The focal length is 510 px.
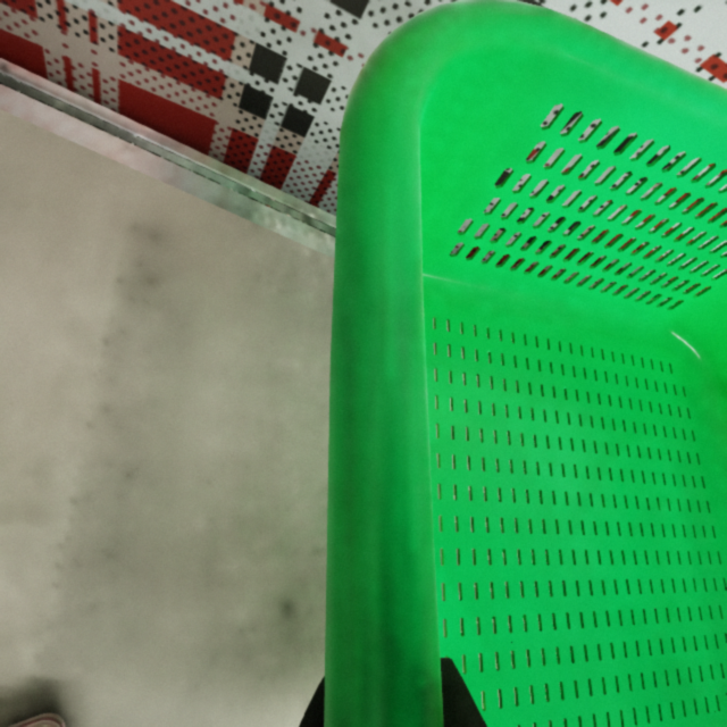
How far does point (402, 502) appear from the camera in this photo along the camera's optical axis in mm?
73

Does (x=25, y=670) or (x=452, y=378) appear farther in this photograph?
(x=25, y=670)

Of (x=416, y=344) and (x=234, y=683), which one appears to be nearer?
(x=416, y=344)

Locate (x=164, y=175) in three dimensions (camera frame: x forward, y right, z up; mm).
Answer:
(355, -138, 130)

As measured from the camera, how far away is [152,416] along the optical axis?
11.42 inches

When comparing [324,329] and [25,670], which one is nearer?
[25,670]

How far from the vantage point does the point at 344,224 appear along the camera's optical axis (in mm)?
92

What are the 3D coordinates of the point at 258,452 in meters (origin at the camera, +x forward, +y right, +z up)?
(0.309, -0.063, -0.054)

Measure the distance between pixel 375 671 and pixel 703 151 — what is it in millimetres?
186

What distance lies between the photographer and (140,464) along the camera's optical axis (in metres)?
0.280

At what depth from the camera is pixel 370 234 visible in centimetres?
8.8

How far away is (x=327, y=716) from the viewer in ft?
0.223

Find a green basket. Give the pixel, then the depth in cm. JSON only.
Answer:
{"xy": [604, 479], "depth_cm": 22.0}

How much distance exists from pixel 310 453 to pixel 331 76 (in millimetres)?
239

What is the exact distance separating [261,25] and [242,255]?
134 millimetres

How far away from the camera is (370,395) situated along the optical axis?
0.078 meters

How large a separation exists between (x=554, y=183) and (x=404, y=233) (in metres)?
0.111

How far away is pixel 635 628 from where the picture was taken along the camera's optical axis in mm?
202
